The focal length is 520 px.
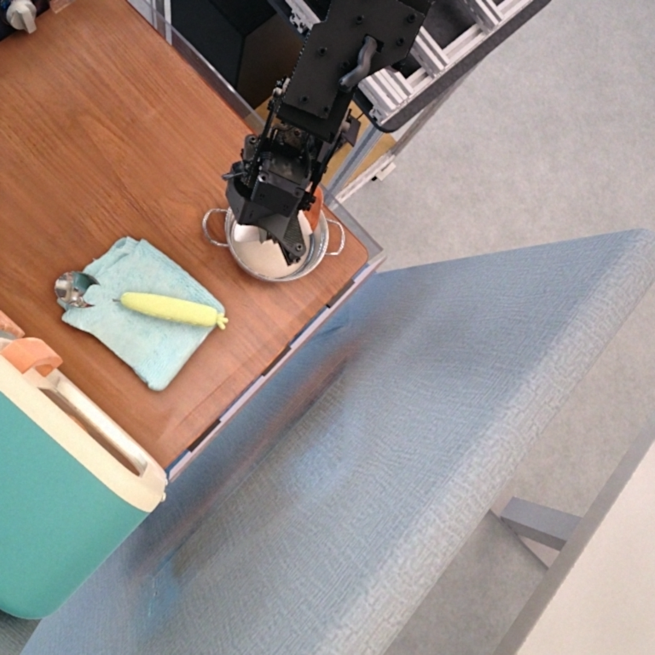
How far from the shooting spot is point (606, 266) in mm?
382

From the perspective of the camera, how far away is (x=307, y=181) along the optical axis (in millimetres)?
318

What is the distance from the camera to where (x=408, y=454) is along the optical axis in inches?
14.60

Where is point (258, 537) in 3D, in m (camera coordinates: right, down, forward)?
(-0.056, 0.170, 0.421)

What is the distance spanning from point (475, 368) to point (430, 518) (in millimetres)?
129

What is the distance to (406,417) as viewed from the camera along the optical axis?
40.9 centimetres

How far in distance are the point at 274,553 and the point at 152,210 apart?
0.33 metres

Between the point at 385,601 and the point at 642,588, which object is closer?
the point at 385,601

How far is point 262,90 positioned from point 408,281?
61.0 centimetres

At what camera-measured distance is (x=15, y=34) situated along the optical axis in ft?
1.60

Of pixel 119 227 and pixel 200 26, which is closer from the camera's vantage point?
pixel 119 227

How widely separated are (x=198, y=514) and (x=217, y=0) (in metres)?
0.72

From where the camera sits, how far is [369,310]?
25.87 inches

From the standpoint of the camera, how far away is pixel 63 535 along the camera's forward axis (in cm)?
31.0

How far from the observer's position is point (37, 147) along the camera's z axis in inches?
18.93

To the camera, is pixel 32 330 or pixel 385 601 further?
pixel 32 330

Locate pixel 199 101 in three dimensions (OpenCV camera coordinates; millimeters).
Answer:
(-129, -229, 527)

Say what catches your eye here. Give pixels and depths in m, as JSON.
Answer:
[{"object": "spoon", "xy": [185, 308], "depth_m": 0.476}]
